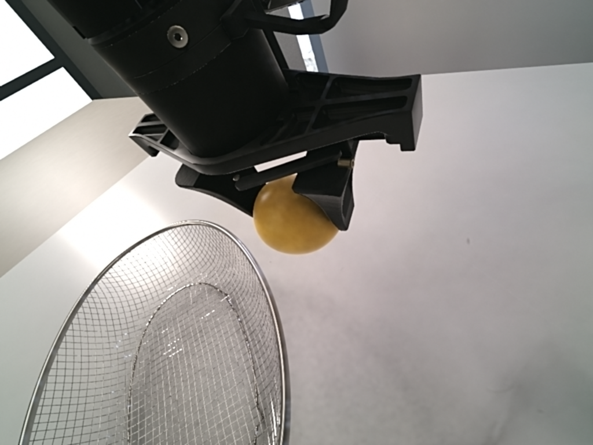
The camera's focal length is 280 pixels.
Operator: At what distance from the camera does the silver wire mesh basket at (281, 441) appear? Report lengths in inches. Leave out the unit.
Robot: 6.1
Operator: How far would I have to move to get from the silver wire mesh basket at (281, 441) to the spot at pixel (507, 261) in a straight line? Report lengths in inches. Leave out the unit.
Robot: 9.0
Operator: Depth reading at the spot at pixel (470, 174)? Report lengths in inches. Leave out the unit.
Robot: 12.7
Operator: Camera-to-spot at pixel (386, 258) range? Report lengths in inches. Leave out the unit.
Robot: 11.3
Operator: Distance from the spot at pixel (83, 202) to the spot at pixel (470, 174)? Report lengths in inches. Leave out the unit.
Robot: 30.7
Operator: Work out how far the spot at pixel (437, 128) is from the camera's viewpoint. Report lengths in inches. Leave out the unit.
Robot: 15.5
